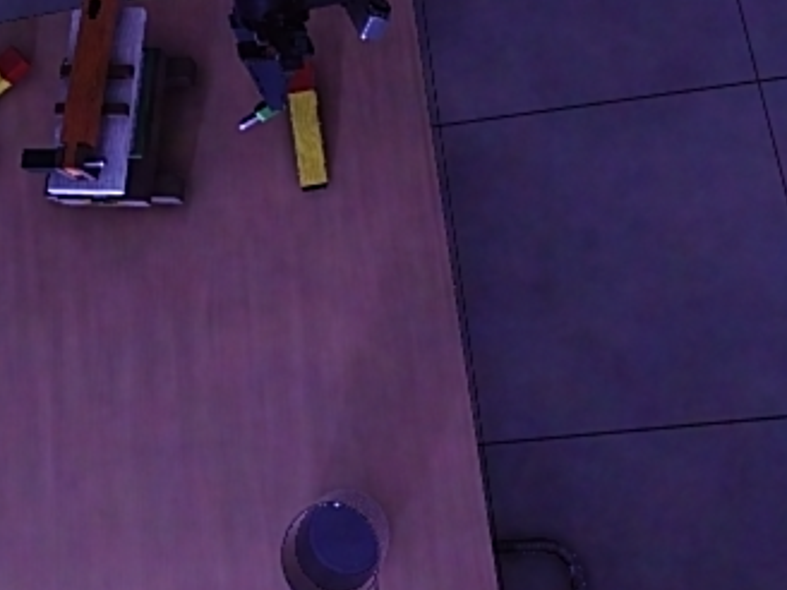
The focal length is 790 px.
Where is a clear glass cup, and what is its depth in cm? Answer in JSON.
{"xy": [349, 538], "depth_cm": 64.9}
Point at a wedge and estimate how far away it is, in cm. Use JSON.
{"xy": [303, 118], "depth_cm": 79.2}
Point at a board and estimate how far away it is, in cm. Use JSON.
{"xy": [125, 49], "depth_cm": 76.8}
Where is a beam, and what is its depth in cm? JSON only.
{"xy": [80, 121], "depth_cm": 72.1}
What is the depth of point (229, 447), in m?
0.737
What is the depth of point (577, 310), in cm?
143.7
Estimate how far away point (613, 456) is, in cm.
137.0
